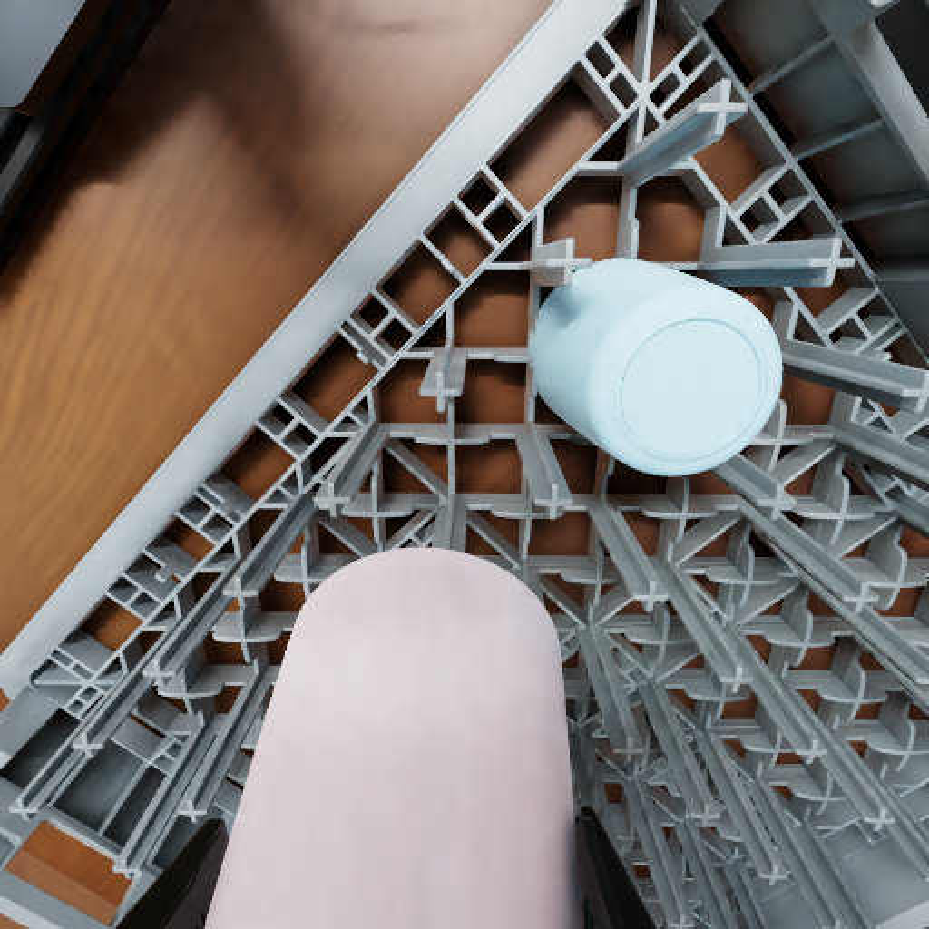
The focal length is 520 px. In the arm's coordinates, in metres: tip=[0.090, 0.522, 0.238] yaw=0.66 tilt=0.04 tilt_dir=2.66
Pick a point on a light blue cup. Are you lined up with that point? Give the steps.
Light blue cup: at (616, 376)
Where the gripper would land: (448, 477)
Gap right in the picture: about 0.053 m
Gap up in the picture: about 0.074 m
Picture right, in the arm's axes = (cos(yaw), sin(yaw)) = (cos(0.66), sin(0.66)) = (0.790, 0.613)
Picture up, in the arm's axes = (-sin(yaw), cos(yaw)) = (-0.613, 0.790)
Move = gap right * picture right + gap up * picture up = 0.053 * (0.790, 0.613) + 0.074 * (-0.613, 0.790) = (-0.003, 0.091) m
Target = tip + move = (0.090, 0.522) + (-0.003, 0.091) = (0.087, 0.613) m
Distance to move = sqrt((-0.003)^2 + 0.091^2) = 0.091 m
Lined up (within 0.02 m)? 0.091 >= 0.02, so no
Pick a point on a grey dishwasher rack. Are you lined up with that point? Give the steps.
Grey dishwasher rack: at (851, 875)
Where the gripper would land: (448, 477)
Gap right in the picture: about 0.257 m
Gap up in the picture: about -0.260 m
Picture right, in the arm's axes = (cos(yaw), sin(yaw)) = (cos(0.66), sin(0.66)) = (0.790, 0.613)
Picture up, in the arm's axes = (-sin(yaw), cos(yaw)) = (-0.613, 0.790)
Move = gap right * picture right + gap up * picture up = 0.257 * (0.790, 0.613) + (-0.260) * (-0.613, 0.790) = (0.362, -0.048) m
Target = tip + move = (0.090, 0.522) + (0.362, -0.048) = (0.452, 0.474) m
Distance to move = sqrt(0.362^2 + (-0.048)^2) = 0.365 m
Lined up (within 0.02 m)? 0.365 >= 0.02, so no
